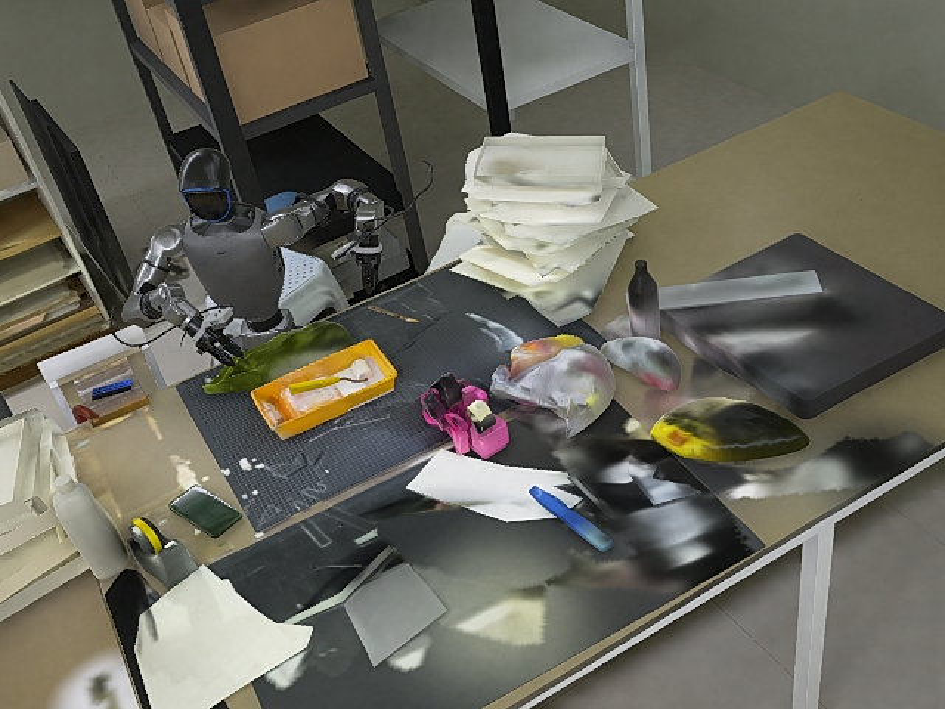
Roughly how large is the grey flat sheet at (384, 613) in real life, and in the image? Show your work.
Physical size ≈ 15.2 cm
Opposite edges: (359, 634), (425, 582)
Size in the image = √((425 - 359)² + (634 - 582)²) = 84 px
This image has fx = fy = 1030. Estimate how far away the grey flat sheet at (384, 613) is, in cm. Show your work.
Distance from the camera = focal length · physical size / size in the image = 1030 · 15.2 / 84 = 186.4 cm
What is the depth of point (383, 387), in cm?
231.0
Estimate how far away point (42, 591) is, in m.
2.031
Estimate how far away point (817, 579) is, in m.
1.999
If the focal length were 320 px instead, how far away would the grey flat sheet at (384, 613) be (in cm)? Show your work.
Distance from the camera = focal length · physical size / size in the image = 320 · 15.2 / 84 = 57.9 cm
